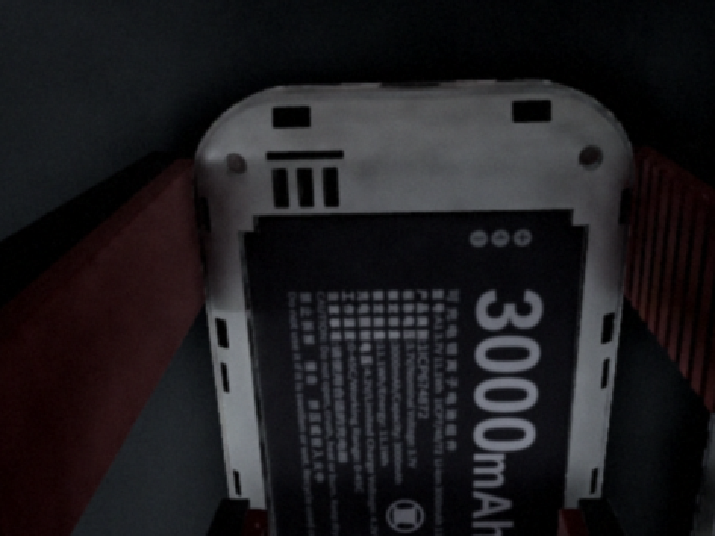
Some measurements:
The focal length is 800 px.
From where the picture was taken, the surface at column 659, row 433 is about 14.2 centimeters away.
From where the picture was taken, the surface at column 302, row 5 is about 11.5 centimeters away.
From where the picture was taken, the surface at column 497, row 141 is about 10.7 centimeters away.
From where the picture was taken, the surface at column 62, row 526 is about 6.8 centimeters away.
